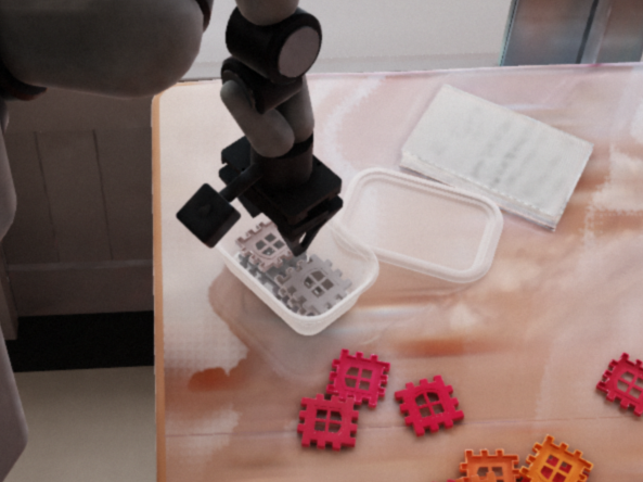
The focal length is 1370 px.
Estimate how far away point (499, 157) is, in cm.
144.4
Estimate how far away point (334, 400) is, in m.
1.27
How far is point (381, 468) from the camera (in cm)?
123.3
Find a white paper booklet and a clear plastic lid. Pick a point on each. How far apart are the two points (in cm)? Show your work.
White paper booklet: pixel (453, 132), depth ≈ 146.4 cm
Clear plastic lid: pixel (388, 212), depth ≈ 141.0 cm
Gap across the image ≈ 11.2 cm
Depth gap = 146.4 − 141.0 = 5.4 cm
Total distance = √(gap across the image² + depth gap²) = √(11.2² + 5.4²) = 12.4 cm
